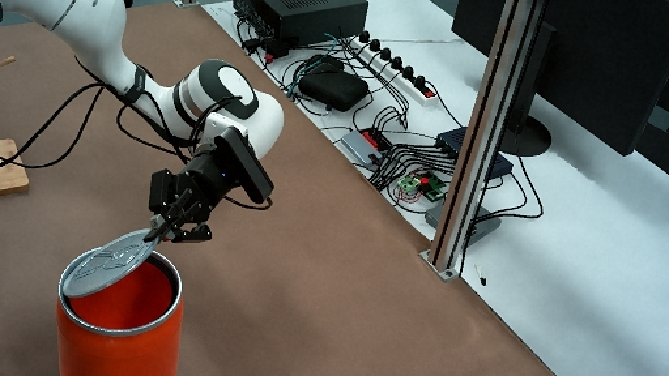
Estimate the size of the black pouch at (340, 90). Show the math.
Real size ~ 14.9 cm
Opposite edges: (307, 74), (361, 100)
Apparent size = sqrt((361 - 307)**2 + (100 - 74)**2) = 60 px
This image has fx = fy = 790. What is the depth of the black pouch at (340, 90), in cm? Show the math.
Depth = focal length * real size / apparent size = 790 * 14.9 / 60 = 196.2 cm
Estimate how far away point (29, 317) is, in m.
1.307
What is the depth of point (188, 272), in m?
1.440
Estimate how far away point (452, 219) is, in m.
1.438
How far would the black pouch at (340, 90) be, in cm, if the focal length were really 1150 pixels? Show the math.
Depth = focal length * real size / apparent size = 1150 * 14.9 / 60 = 285.6 cm
